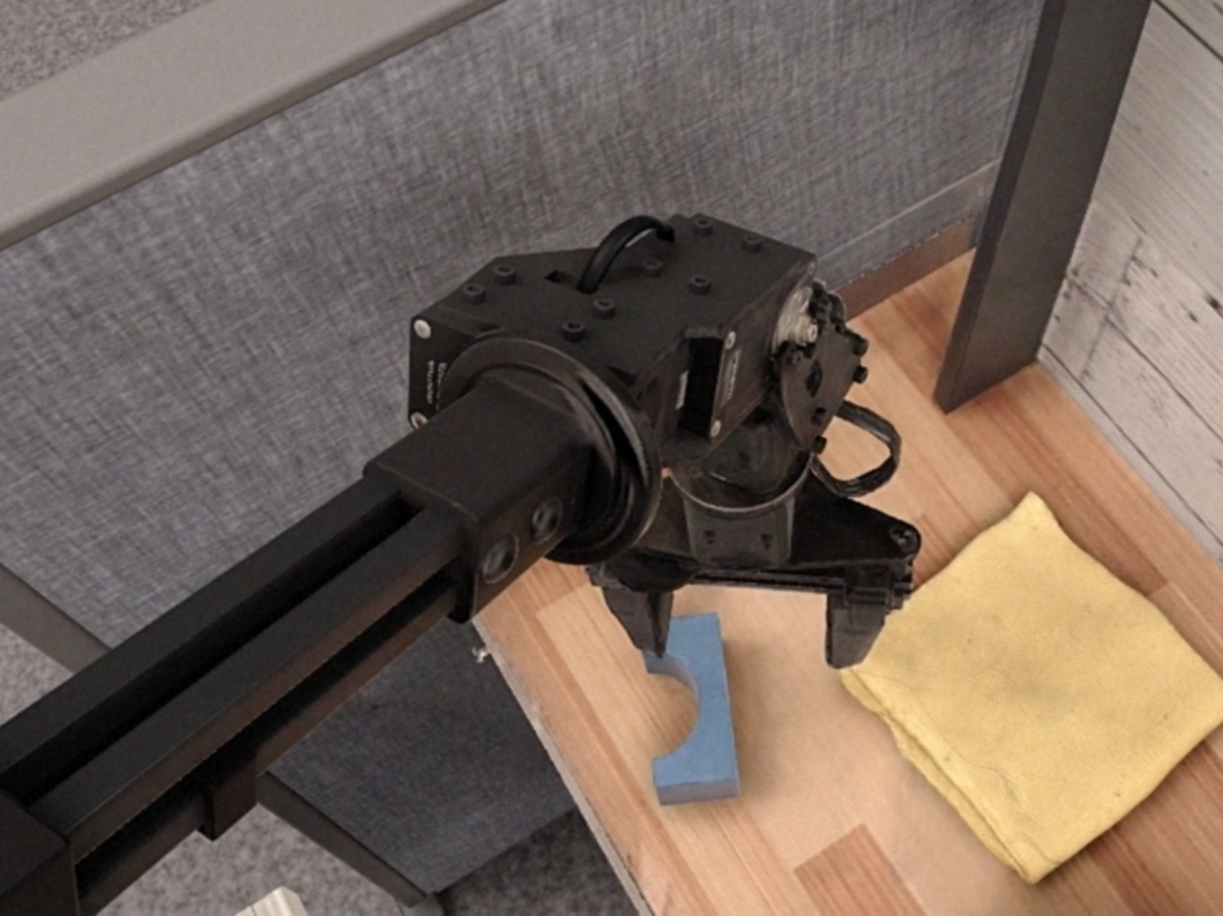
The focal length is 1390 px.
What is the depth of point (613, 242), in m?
0.28
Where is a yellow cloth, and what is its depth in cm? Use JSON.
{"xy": [1011, 679], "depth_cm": 51.0}
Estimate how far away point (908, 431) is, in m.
0.57
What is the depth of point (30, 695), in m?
1.19
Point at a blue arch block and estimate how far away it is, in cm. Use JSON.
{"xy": [691, 647], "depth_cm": 50.5}
